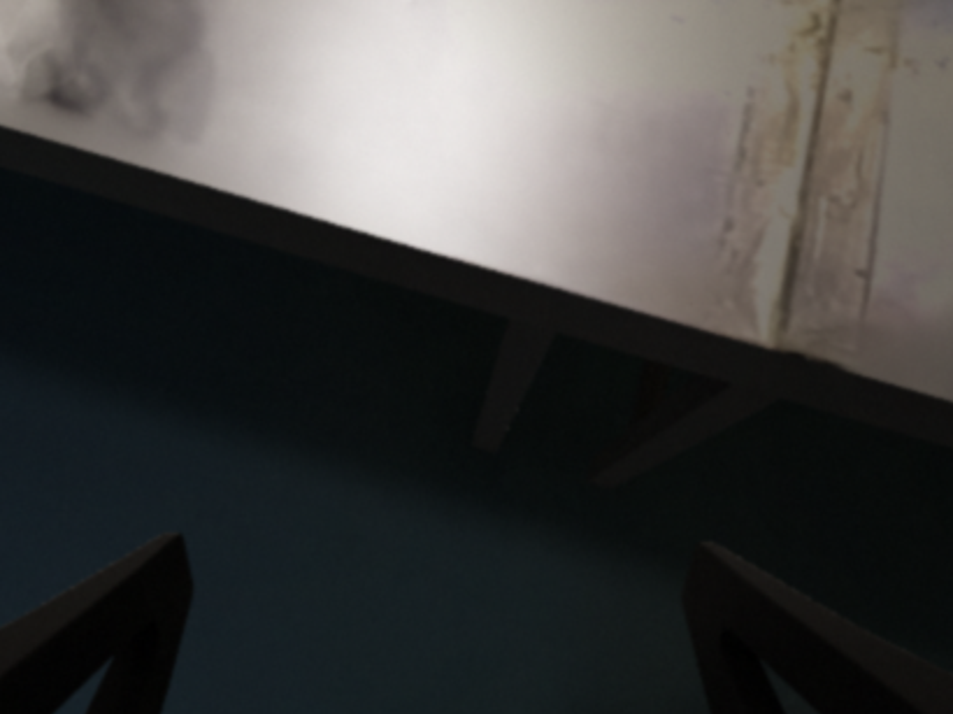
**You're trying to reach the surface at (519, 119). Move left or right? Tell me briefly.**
I'd say right.

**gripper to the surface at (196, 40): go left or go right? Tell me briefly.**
Easy: left.

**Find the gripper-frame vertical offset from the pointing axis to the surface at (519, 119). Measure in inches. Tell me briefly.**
Move the gripper 2.2 inches up.

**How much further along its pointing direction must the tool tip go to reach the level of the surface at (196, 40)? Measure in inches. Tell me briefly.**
Estimated 9.6 inches.

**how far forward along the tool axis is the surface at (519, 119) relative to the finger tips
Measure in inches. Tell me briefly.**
The surface at (519, 119): 8.4 inches.

